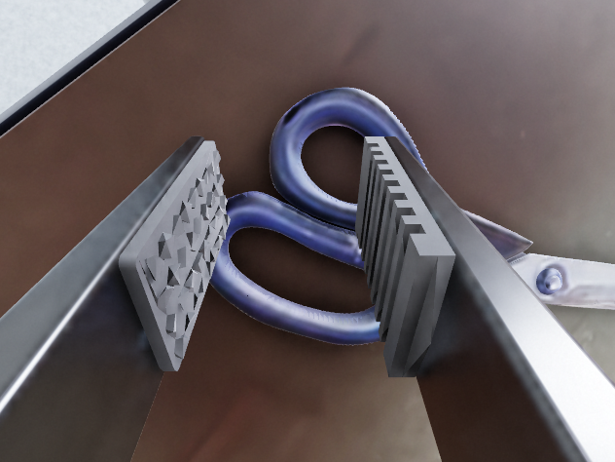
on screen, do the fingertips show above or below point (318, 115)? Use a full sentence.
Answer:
The fingertips appear below point (318, 115) in the image.
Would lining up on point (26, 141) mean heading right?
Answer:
no
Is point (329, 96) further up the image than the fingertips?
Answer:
Yes.
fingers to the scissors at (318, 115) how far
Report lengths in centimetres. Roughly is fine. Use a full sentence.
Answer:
From the end effector fingertips to the scissors at (318, 115) it is 3 centimetres.
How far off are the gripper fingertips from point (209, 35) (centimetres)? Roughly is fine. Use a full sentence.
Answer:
The separation between the fingertips and point (209, 35) measures 6 centimetres.
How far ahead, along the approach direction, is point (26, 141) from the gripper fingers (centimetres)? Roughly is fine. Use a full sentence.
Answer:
Measured along the approach axis, the fingertips are short of point (26, 141) by 3 centimetres.
